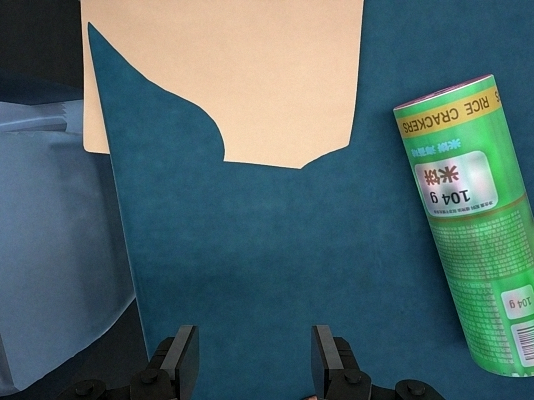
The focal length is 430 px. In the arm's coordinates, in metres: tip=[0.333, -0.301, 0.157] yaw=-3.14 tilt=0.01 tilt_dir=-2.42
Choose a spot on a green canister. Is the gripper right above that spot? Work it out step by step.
Green canister: at (464, 164)
Spot straight below the gripper: (259, 249)
Gap right in the image ≈ 0.128 m
Gap up in the image ≈ 0.072 m
Image right, in the arm's axes = (cos(yaw), sin(yaw)) = (cos(-3.14), sin(-3.14)) = (-1.000, -0.002)
Image up, in the arm's axes = (-sin(yaw), cos(yaw)) = (0.002, -1.000)
Move = gap right × image right + gap up × image up = 0.128 × (-1.000, -0.002) + 0.072 × (0.002, -1.000) = (-0.128, -0.072) m
New position = tip + move = (0.333, -0.301) + (-0.128, -0.072) = (0.205, -0.373) m
Length of the move = √((-0.128)² + (-0.072)²) = 0.147 m
Lined up (within 0.02 m)? 0.147 ≥ 0.02, so no
